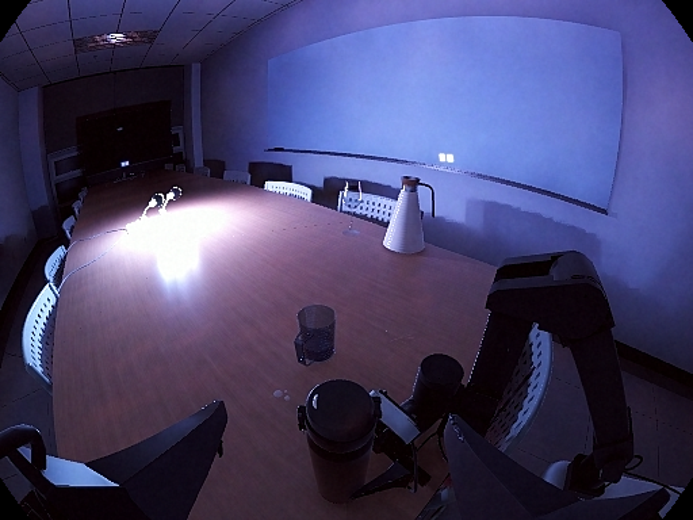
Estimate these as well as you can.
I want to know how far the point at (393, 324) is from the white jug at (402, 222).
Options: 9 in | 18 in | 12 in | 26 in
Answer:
18 in
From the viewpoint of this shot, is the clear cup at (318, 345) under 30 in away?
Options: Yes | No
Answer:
Yes
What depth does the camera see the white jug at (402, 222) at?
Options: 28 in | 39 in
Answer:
39 in
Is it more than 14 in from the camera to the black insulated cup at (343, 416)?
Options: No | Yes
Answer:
No
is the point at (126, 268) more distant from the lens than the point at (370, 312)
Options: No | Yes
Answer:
Yes
